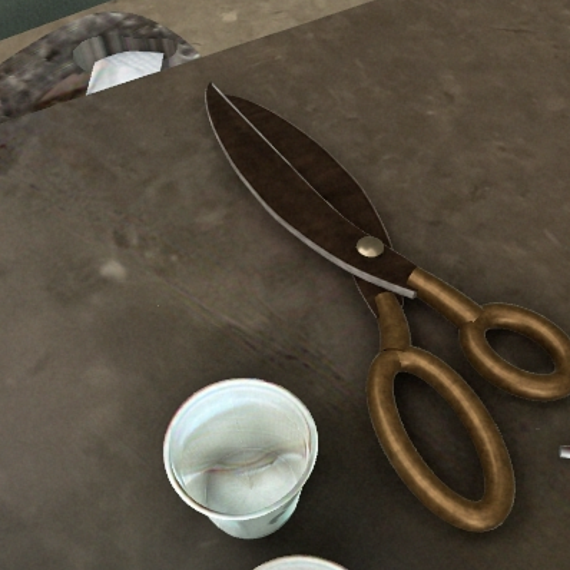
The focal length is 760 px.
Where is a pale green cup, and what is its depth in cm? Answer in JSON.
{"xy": [215, 464], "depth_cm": 30.2}
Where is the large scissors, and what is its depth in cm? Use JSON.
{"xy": [343, 209], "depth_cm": 36.6}
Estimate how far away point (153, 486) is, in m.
0.304
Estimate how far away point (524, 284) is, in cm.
34.9
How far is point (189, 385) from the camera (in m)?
0.327
